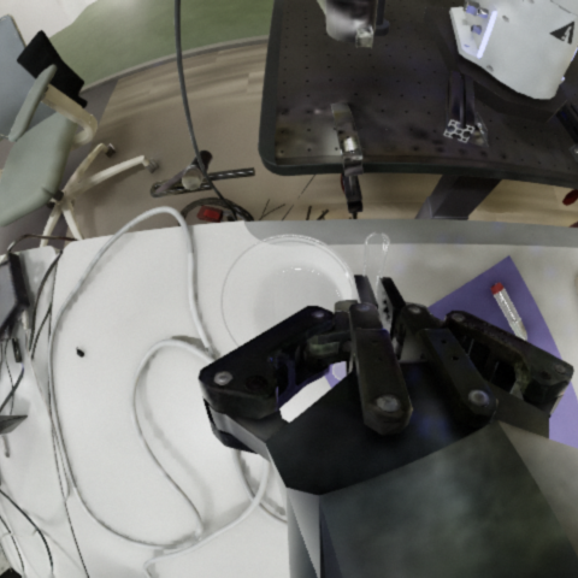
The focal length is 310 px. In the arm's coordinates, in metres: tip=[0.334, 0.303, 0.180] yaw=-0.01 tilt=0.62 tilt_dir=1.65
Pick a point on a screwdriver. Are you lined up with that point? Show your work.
Screwdriver: at (503, 301)
Going straight down, the gripper lands at: (352, 318)
Error right in the picture: about 0.169 m
Error up in the picture: about 0.016 m
Picture right, in the arm's axes = (cos(yaw), sin(yaw)) = (cos(-0.01), sin(-0.01)) = (1.000, -0.010)
Picture up, in the arm's axes = (-sin(yaw), cos(yaw)) = (0.010, 1.000)
Move = error right * picture right + error up * picture up = 0.169 * (1.000, -0.010) + 0.016 * (0.010, 1.000) = (0.169, 0.014) m
Target = tip + move = (0.334, 0.303) + (0.169, 0.014) = (0.503, 0.317) m
Distance to move = sqrt(0.169^2 + 0.014^2) = 0.170 m
Lined up (within 0.02 m)? 0.170 >= 0.02, so no
